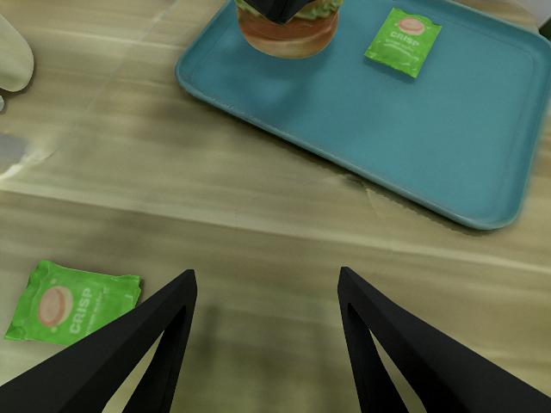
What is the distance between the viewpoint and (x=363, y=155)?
0.212 m

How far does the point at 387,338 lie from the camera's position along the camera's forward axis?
0.068 meters

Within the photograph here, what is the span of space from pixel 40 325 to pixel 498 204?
332mm

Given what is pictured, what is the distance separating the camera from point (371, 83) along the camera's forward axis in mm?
234

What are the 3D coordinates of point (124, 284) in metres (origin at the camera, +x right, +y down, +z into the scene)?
(-0.103, 0.053, 0.172)

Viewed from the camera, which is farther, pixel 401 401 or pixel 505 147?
pixel 505 147

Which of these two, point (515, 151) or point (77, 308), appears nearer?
point (77, 308)

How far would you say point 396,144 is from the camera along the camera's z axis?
0.706 feet

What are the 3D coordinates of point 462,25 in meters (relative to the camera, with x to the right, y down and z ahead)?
(0.189, -0.183, 0.256)

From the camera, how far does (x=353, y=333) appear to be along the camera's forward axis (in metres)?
0.094

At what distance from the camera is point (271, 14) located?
127mm

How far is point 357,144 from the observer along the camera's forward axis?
0.705 ft

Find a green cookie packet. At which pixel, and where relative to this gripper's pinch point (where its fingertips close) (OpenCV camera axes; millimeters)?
[404, 38], offset (120, -184, 117)

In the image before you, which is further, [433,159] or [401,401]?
[433,159]

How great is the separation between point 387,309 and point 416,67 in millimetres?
237

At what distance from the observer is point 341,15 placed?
25.9cm

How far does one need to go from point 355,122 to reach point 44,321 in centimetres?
26.7

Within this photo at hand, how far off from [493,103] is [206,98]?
0.841ft
